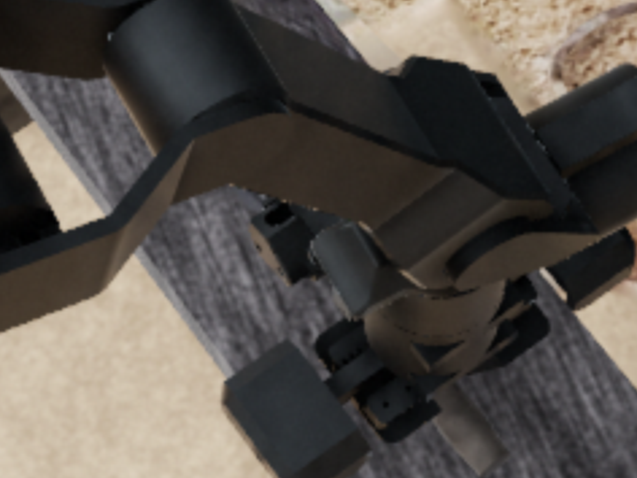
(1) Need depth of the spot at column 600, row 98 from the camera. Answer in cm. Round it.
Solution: 76 cm
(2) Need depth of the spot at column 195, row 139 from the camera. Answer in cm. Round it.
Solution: 52 cm
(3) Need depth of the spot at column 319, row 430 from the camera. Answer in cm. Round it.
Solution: 84 cm
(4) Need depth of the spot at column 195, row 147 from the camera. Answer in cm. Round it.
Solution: 52 cm
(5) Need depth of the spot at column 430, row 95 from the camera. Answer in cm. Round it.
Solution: 67 cm
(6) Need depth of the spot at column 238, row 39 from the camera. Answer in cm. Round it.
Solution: 54 cm
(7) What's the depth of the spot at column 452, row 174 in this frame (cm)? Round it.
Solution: 66 cm
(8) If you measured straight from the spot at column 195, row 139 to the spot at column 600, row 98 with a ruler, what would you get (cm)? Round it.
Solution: 28 cm
